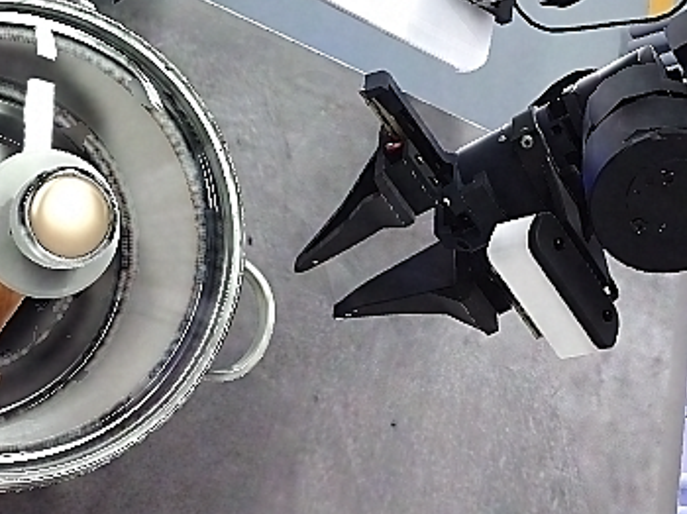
### Depth estimate for the point at (232, 50), please. [mm] Digits only.
795

### Pick the farther one: the point at (234, 442) or the point at (654, 169).
point at (234, 442)

### Judge whether the point at (460, 393) lies more than 610 mm away from the camera.
Yep.

### Say how far the point at (564, 187) is from the point at (654, 169). [mm] Digits only.
71

### Range to the point at (564, 187) in mm? Digits only.
498

### What depth does the camera see the point at (12, 183) at in mm? Digits only.
527

### Distance of the point at (240, 338) from the lens in mm? Digits only.
780

